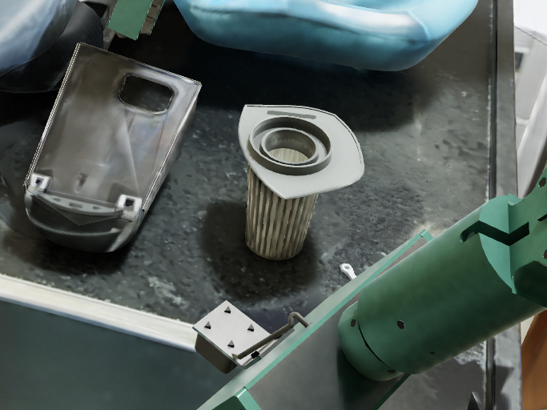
<question>Report the depth value at the translucent dark dust container at (72, 166). (in inches)</question>
<answer>approx. 27.4 inches</answer>
<question>Estimate the translucent dark dust container at (72, 166)'s real width, not how big it looks in the image. (in inches)</question>
<answer>approx. 3.9 inches</answer>
<question>What's the end-to-end length of the translucent dark dust container at (72, 166) (inches)?</question>
<answer>approx. 6.2 inches</answer>
